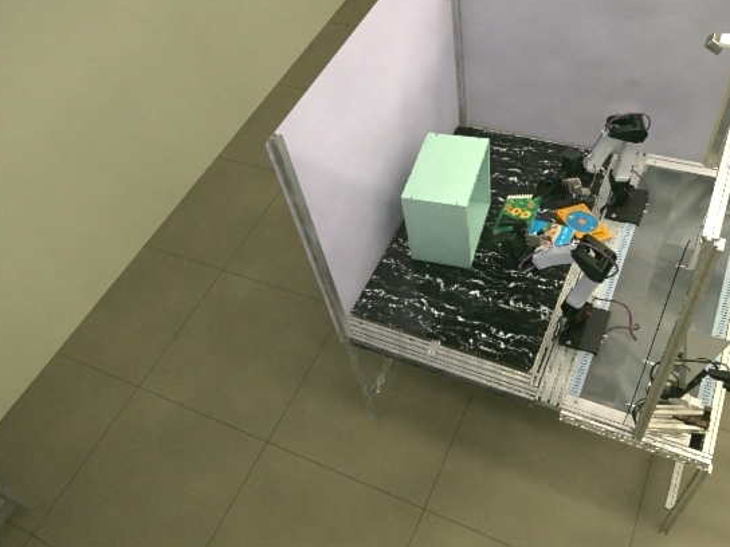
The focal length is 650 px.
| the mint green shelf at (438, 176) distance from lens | 7.6 feet. |
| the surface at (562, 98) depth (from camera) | 8.8 feet. |
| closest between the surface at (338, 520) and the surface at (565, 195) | The surface at (565, 195). |
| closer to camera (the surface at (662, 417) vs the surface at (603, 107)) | The surface at (662, 417). |
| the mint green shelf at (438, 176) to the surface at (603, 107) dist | 2.8 feet. |
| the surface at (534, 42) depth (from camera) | 8.3 feet. |
